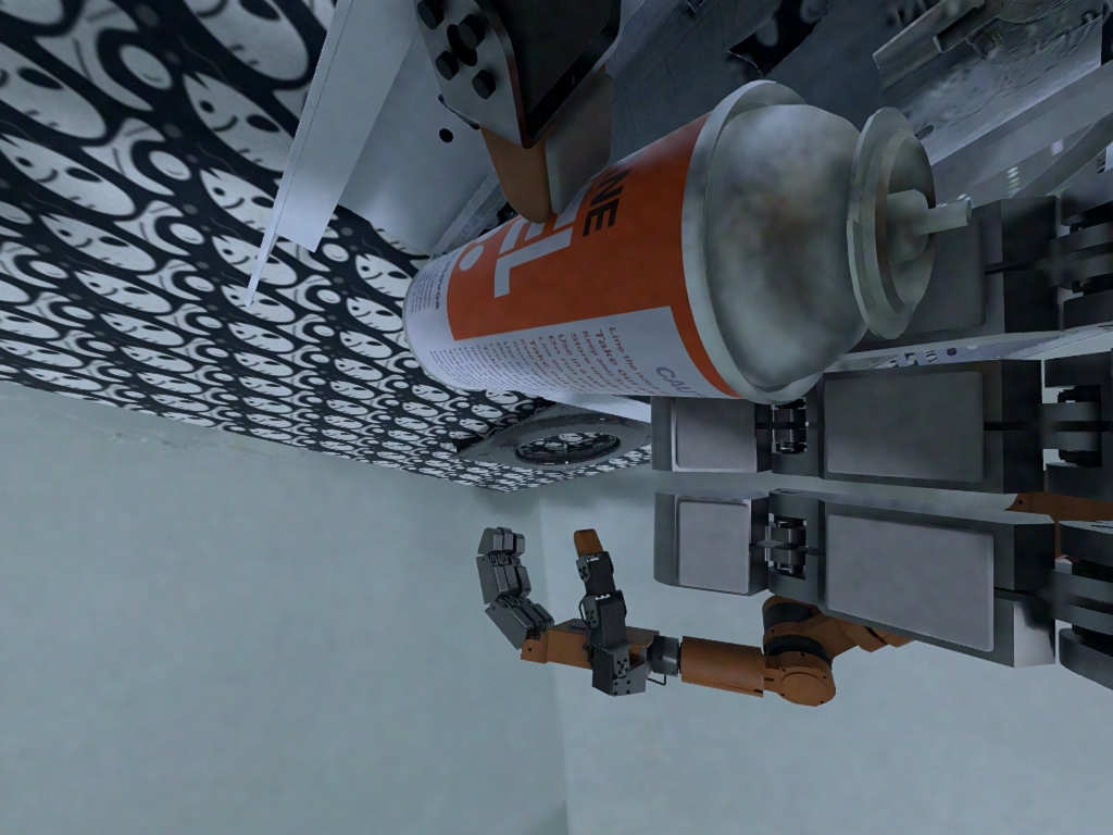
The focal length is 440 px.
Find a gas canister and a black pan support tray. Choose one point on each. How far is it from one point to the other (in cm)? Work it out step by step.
Gas canister: pixel (796, 252), depth: about 7.5 cm
Black pan support tray: pixel (499, 446), depth: about 50.1 cm
Offset in the image plane: about 12.2 cm
Depth offset = 50.1 - 7.5 = 42.6 cm
Total distance = sqrt(offset in the image plane^2 + depth offset^2) = sqrt(12.2^2 + 42.6^2) = 44.3 cm
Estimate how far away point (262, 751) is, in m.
0.473
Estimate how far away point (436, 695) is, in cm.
67.7
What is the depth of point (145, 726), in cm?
40.3
